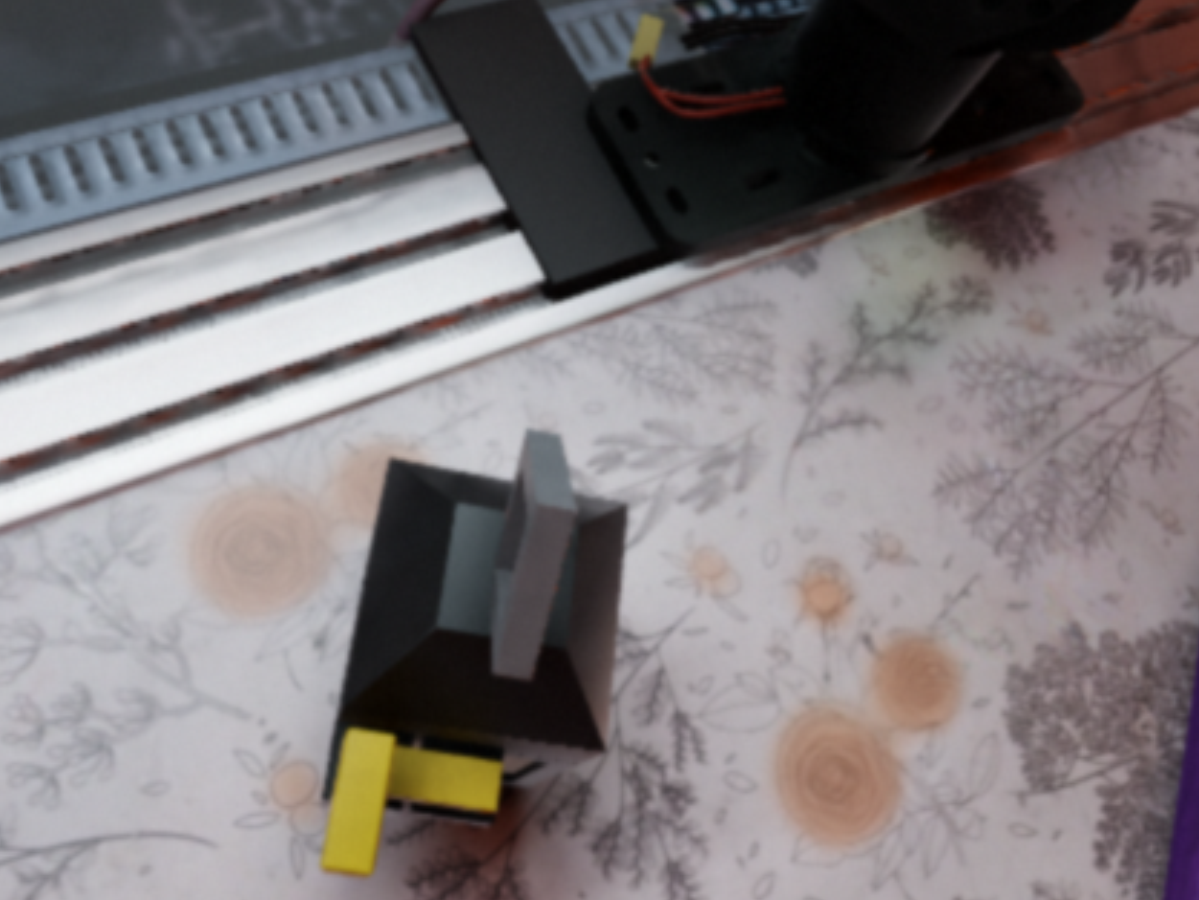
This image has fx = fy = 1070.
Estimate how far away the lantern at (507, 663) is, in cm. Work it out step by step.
Actual size ~ 5.6 cm
Edges: (351, 638), (611, 681)
Size in pixels = sqrt((611 - 351)**2 + (681 - 638)**2) = 264 px
Distance = focal length * actual size / size in pixels = 1070 * 5.6 / 264 = 22.7 cm
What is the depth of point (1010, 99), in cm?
42.0
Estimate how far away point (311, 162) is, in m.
0.362
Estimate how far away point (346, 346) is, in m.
0.337
